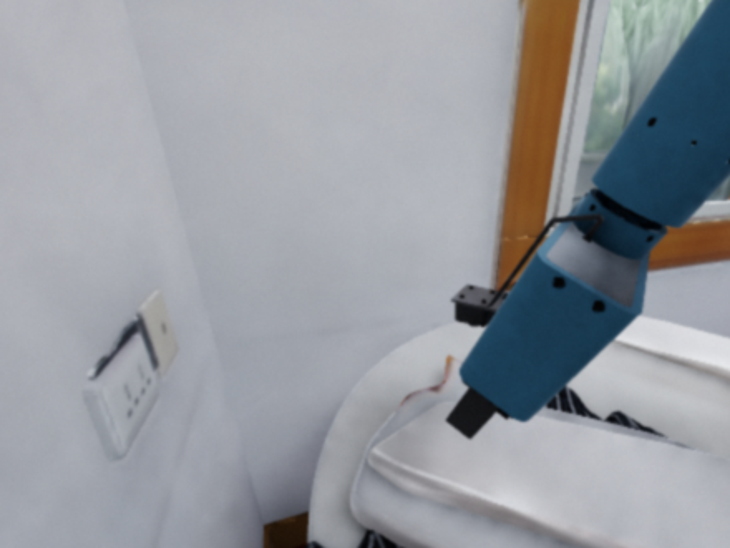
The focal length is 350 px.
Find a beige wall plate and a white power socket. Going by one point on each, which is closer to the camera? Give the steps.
Beige wall plate: at (158, 316), depth: about 44.5 cm
White power socket: at (133, 397), depth: about 33.7 cm
Depths: 33.7 < 44.5
Answer: white power socket
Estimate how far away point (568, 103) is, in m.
0.781
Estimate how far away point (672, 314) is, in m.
1.236
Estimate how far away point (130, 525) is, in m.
0.320
